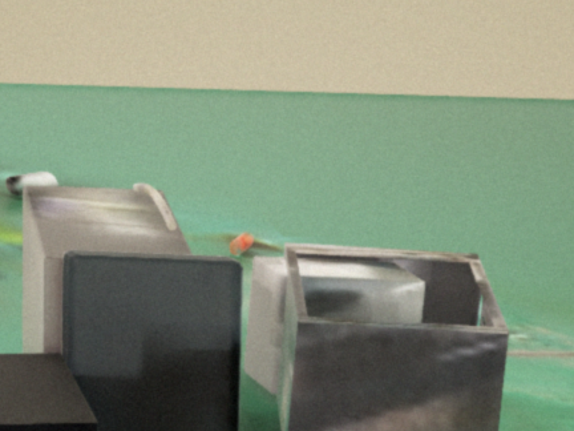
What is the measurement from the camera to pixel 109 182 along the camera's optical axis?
15.988 feet

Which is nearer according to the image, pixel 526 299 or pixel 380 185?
pixel 526 299

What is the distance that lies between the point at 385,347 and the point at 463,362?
0.296ft

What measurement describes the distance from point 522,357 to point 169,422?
0.769m

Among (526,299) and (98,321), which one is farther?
(526,299)

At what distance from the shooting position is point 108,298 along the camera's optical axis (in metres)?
3.404

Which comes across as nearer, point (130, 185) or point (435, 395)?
point (435, 395)

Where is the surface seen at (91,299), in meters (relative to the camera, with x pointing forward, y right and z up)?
(3.403, -0.215, -0.092)

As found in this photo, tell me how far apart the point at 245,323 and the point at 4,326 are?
1.064 ft

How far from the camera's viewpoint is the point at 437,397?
140.39 inches

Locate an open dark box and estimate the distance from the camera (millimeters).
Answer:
[370, 382], 3559 millimeters

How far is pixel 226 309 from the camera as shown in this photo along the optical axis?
11.217ft

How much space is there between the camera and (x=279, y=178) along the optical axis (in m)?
4.979

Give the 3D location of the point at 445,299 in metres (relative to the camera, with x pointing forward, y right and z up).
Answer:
(3.900, 0.199, -0.106)

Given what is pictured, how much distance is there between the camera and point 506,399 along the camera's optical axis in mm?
3877

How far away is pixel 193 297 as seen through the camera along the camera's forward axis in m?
3.413

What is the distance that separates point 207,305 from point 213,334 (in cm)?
3.4

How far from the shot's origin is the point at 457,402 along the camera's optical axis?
3568 millimetres
